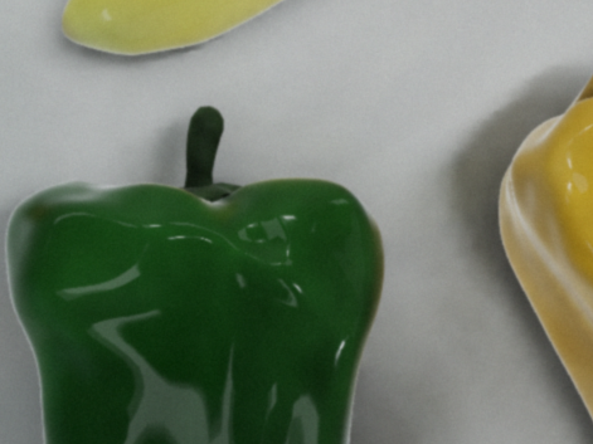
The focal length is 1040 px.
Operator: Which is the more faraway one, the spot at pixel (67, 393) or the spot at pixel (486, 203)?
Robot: Comparing how far the spot at pixel (67, 393) and the spot at pixel (486, 203) are from the camera, the farther is the spot at pixel (486, 203).
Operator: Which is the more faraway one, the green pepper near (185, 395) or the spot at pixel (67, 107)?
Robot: Comparing how far the green pepper near (185, 395) and the spot at pixel (67, 107) are from the camera, the farther is the spot at pixel (67, 107).
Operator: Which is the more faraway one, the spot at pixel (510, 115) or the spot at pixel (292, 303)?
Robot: Comparing how far the spot at pixel (510, 115) and the spot at pixel (292, 303) are from the camera, the farther is the spot at pixel (510, 115).
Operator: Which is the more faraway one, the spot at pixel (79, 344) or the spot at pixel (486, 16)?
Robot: Comparing how far the spot at pixel (79, 344) and the spot at pixel (486, 16) are from the camera, the farther is the spot at pixel (486, 16).
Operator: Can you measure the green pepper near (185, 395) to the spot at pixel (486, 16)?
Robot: The straight-line distance between the green pepper near (185, 395) and the spot at pixel (486, 16) is 118 millimeters.
